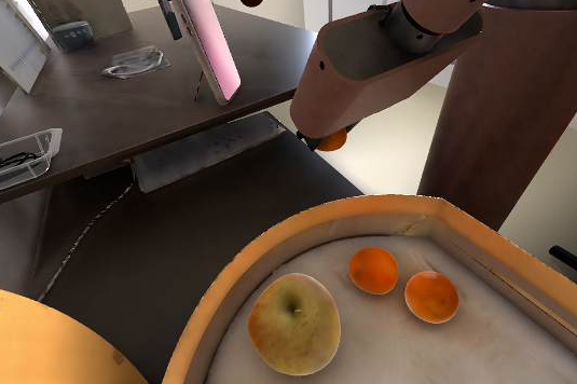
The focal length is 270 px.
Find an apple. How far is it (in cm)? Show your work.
Location: (305, 329)
Edges: (262, 292), (330, 360)
Size in the image = sqrt((330 - 262)^2 + (360 - 292)^2) = 96 px
Physical size: about 7.2 cm
Depth = focal length * physical size / size in the image = 270 * 7.2 / 96 = 20.2 cm
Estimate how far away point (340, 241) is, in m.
0.323
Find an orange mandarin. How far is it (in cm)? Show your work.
Location: (433, 301)
Edges: (414, 314), (449, 279)
Size in the image = sqrt((449 - 414)^2 + (314 - 279)^2) = 49 px
Physical size: about 4.3 cm
Depth = focal length * physical size / size in the image = 270 * 4.3 / 49 = 23.7 cm
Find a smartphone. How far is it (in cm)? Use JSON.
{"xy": [198, 13], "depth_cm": 32.4}
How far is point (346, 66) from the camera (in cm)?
16.8
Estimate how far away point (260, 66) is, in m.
0.481
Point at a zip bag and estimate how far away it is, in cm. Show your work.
Location: (128, 66)
Edges: (101, 71), (163, 56)
Size in the image = sqrt((163 - 101)^2 + (71 - 56)^2) = 64 px
Physical size: about 12.8 cm
Depth = focal length * physical size / size in the image = 270 * 12.8 / 64 = 54.0 cm
